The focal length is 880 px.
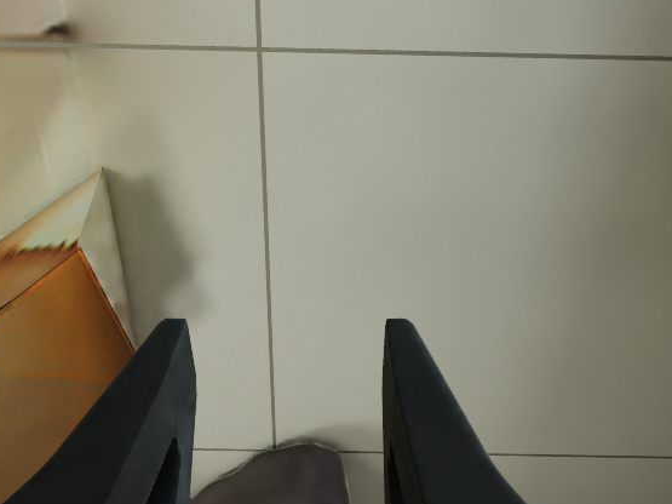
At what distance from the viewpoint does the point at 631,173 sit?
3.836ft

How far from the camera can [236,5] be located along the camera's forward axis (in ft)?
3.322

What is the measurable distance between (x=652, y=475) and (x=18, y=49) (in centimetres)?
130.1

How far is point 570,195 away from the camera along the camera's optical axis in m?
1.194

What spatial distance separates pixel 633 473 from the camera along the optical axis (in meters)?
1.622

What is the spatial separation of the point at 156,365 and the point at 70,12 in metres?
1.006

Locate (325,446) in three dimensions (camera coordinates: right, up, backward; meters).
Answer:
(-0.019, -0.343, -1.549)

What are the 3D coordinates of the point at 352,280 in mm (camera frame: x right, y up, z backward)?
(25, -42, -1300)

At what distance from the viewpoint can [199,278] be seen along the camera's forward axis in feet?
4.258

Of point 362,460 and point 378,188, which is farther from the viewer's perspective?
point 362,460

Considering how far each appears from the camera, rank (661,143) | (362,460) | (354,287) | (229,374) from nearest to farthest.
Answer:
(661,143) < (354,287) < (229,374) < (362,460)

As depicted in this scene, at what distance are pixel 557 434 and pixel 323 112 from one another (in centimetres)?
77.6

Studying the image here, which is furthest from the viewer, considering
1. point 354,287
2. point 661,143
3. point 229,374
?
point 229,374

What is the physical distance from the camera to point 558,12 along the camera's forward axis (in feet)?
3.338

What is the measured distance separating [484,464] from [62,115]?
1.108m

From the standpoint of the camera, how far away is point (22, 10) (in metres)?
1.017

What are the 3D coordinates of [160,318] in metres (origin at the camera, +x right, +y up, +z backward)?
(-0.271, -0.102, -1.354)

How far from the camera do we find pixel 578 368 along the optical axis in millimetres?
1429

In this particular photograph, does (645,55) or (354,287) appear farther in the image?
(354,287)

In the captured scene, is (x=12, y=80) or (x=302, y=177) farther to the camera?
(x=302, y=177)

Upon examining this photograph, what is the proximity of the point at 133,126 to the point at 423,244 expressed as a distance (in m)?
0.430

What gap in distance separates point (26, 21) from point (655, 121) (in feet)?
2.552

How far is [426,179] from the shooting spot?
1.177 metres
